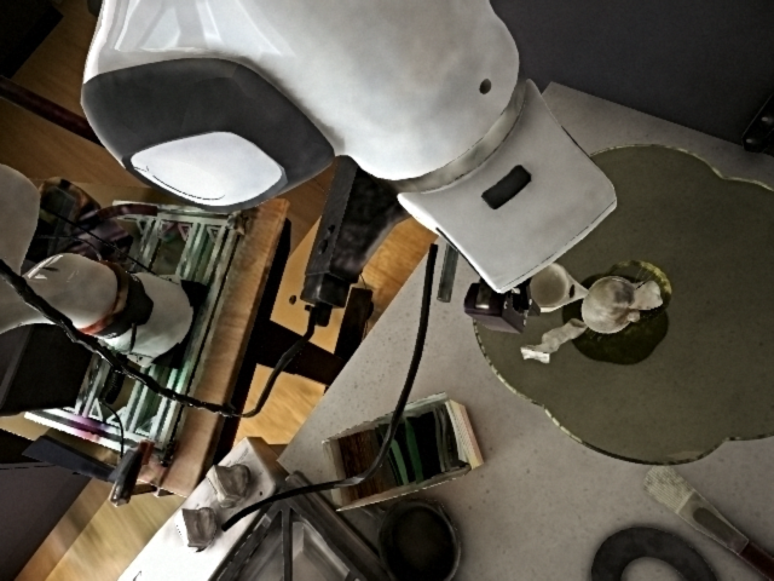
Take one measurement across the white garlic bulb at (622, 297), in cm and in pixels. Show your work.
Physical size ≈ 4.5 cm
Opposite edges: (622, 277), (622, 328)
Size in pixels = 328 - 277 = 51 px
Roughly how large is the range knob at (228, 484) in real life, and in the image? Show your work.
Physical size ≈ 5.1 cm
Opposite edges: (228, 467), (230, 508)
Size in pixels = sqrt((230 - 228)^2 + (508 - 467)^2) = 41 px
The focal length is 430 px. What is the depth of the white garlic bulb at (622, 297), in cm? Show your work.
Depth = focal length * physical size / size in pixels = 430 * 4.5 / 51 = 37.9 cm
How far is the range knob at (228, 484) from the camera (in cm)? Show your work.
Depth = focal length * physical size / size in pixels = 430 * 5.1 / 41 = 53.5 cm
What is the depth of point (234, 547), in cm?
53.2
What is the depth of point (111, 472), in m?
0.790
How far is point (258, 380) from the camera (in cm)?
165.2
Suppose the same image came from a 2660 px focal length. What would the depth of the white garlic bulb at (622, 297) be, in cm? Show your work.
Depth = focal length * physical size / size in pixels = 2660 * 4.5 / 51 = 234.7 cm
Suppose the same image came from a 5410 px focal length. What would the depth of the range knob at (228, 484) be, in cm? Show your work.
Depth = focal length * physical size / size in pixels = 5410 * 5.1 / 41 = 673.0 cm
